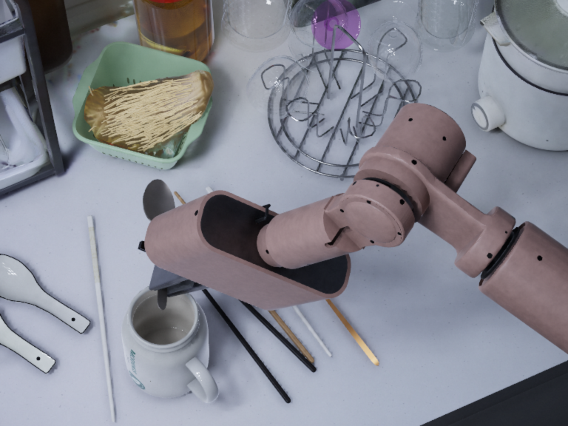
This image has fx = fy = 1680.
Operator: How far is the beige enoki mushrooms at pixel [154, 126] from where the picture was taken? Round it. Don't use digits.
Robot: One hundred seventy-three centimetres.
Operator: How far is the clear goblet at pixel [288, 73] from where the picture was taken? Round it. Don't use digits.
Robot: One hundred seventy-three centimetres.
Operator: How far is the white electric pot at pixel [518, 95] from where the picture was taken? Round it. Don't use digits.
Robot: One hundred seventy-one centimetres.
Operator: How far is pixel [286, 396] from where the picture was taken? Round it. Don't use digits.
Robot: One hundred sixty-four centimetres.
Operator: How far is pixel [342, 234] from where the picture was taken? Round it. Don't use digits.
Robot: One hundred thirty centimetres.
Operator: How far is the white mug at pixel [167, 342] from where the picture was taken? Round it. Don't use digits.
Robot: One hundred sixty-six centimetres.
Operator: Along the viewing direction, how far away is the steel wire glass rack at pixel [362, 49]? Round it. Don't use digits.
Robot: One hundred sixty-six centimetres.
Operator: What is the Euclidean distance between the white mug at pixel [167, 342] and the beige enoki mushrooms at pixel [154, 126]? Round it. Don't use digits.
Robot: Twenty-three centimetres.
